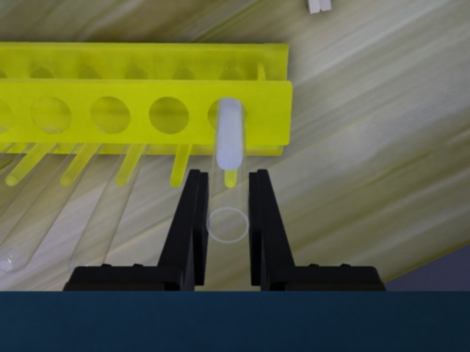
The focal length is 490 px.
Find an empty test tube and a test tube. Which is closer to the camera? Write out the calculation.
Empty test tube: at (17, 239), depth: about 22.2 cm
Test tube: at (222, 200), depth: about 16.9 cm
Comparison: 16.9 < 22.2
Closer: test tube
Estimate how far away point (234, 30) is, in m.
0.331
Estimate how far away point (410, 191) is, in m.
0.384
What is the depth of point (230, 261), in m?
0.415
